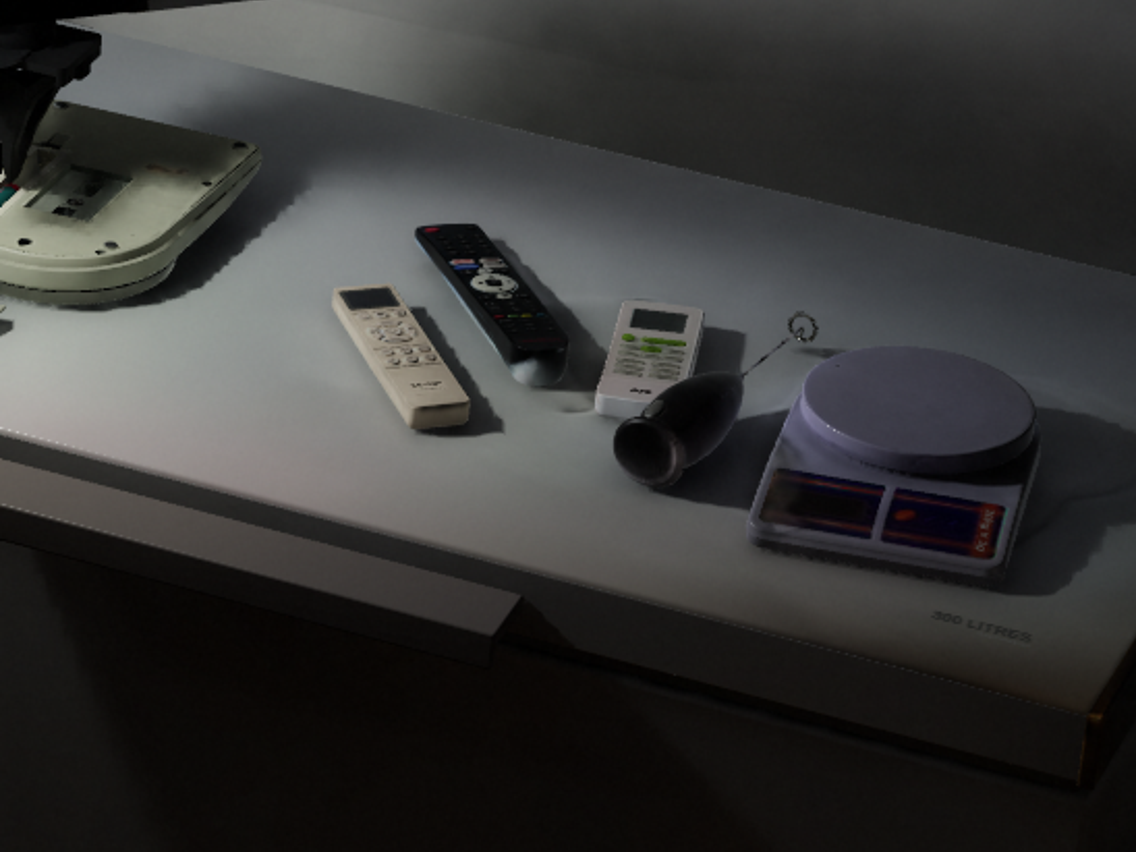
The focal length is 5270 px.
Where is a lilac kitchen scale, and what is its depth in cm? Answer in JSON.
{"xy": [890, 477], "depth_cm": 320.7}
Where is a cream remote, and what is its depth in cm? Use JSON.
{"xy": [386, 326], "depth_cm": 333.1}
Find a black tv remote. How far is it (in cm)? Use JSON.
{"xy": [455, 253], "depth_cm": 343.4}
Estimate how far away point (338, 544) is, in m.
3.153
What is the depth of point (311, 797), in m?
3.240
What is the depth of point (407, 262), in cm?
345.8
